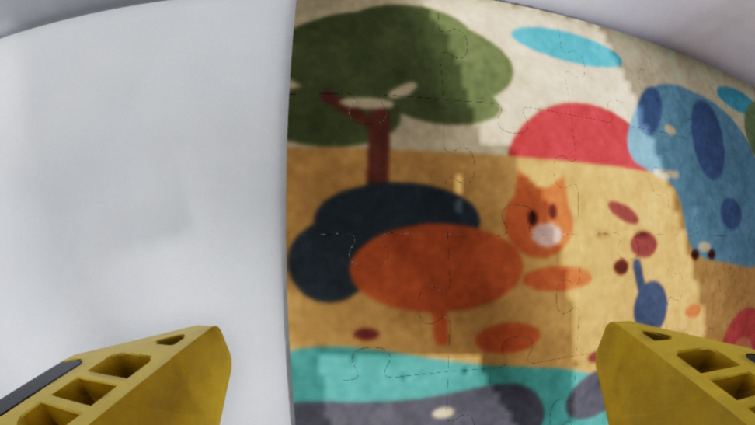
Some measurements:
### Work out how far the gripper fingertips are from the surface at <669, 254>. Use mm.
Measured from the fingertips, the surface at <669, 254> is 130 mm away.

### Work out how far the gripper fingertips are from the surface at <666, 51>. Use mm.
Measured from the fingertips, the surface at <666, 51> is 185 mm away.

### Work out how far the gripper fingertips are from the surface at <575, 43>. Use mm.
Measured from the fingertips, the surface at <575, 43> is 138 mm away.

